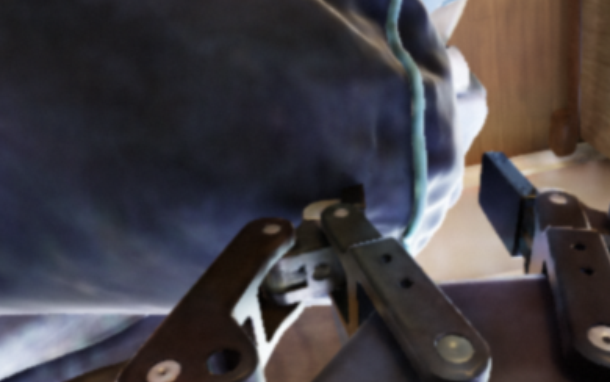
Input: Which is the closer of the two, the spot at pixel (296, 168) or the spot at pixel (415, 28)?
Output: The spot at pixel (296, 168) is nearer the lens.
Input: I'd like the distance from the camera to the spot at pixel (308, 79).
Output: I'd say 13.5 centimeters.
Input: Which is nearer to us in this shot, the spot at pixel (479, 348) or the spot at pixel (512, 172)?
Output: Looks like the spot at pixel (479, 348).
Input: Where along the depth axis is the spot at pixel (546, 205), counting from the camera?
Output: The spot at pixel (546, 205) sits about 11.5 centimeters away.
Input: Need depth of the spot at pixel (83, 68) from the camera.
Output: Close to 13.7 centimeters.
